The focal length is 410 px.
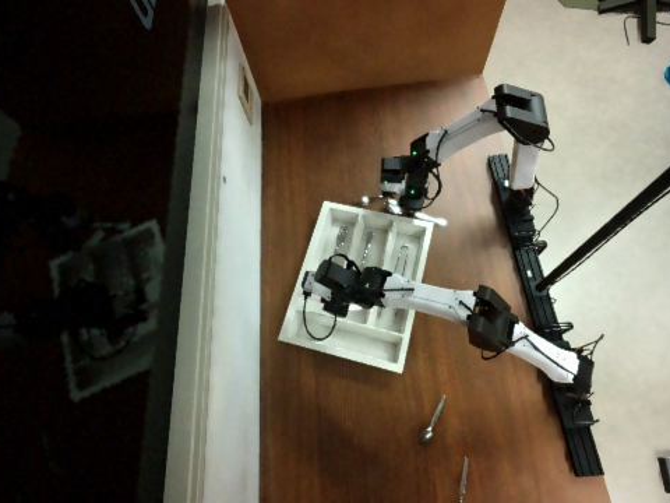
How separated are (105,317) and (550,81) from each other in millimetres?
2620

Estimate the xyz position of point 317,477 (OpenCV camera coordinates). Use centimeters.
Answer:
(-4.2, 54.2, 98.5)

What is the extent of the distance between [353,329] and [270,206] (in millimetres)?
484

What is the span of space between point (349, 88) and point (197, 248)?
933mm

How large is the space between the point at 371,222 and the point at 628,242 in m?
1.459

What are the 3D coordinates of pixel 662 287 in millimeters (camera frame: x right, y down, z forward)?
(1475, 160, 1826)

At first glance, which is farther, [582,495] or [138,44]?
[582,495]

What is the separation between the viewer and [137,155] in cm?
67.4

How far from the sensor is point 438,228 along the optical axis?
1226 mm

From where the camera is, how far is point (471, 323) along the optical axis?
29.35 inches

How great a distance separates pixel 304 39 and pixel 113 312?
41.15 inches

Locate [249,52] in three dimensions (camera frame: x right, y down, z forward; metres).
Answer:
(-0.271, -0.631, 1.299)

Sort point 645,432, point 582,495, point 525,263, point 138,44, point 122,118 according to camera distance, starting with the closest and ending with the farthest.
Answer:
point 122,118 < point 138,44 < point 582,495 < point 525,263 < point 645,432

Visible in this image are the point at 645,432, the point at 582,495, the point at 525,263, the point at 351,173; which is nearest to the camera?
the point at 582,495

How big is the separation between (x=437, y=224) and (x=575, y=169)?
1.333m

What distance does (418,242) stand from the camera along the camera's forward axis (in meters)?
1.211

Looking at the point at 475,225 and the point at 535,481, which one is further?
the point at 475,225

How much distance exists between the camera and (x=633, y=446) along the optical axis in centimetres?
158.7

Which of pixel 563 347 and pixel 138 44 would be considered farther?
pixel 563 347

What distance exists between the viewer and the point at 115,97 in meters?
0.625

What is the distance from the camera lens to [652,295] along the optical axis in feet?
5.955

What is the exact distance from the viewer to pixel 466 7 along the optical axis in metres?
1.211

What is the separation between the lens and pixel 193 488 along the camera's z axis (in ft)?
2.164
